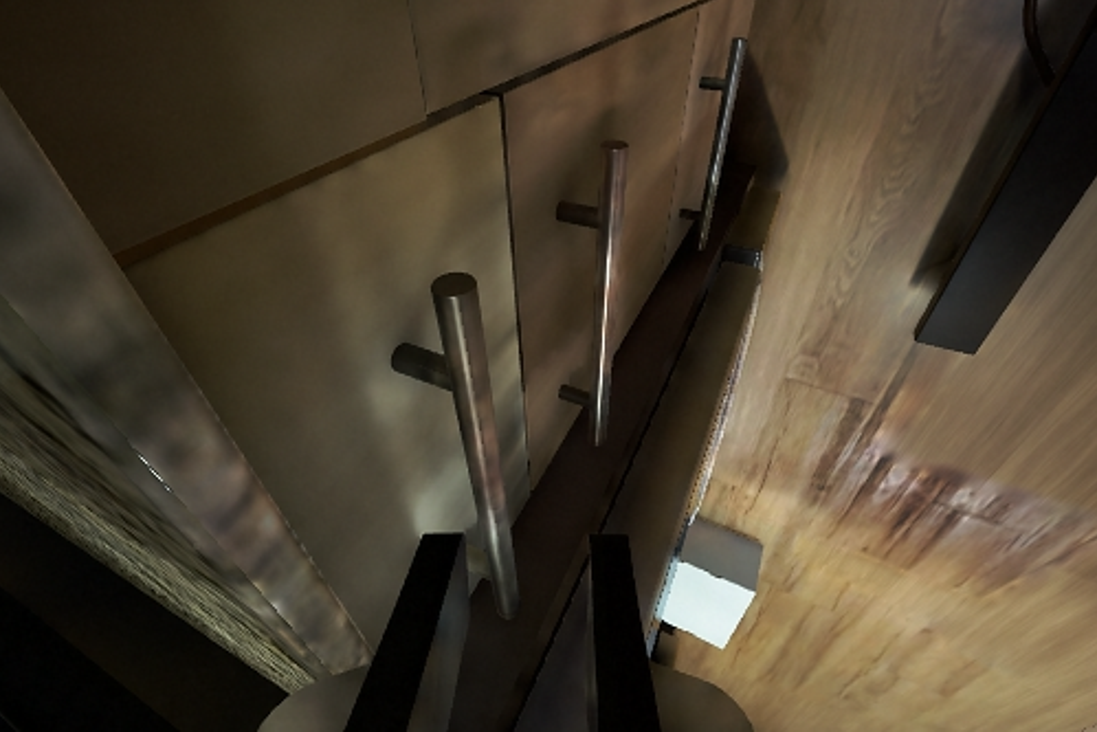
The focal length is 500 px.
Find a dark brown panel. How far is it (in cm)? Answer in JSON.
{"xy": [645, 506], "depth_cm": 33.7}
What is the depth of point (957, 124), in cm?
67.0
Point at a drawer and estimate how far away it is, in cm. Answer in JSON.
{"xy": [559, 122], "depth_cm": 22.0}
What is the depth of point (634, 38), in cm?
27.5
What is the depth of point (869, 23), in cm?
64.9
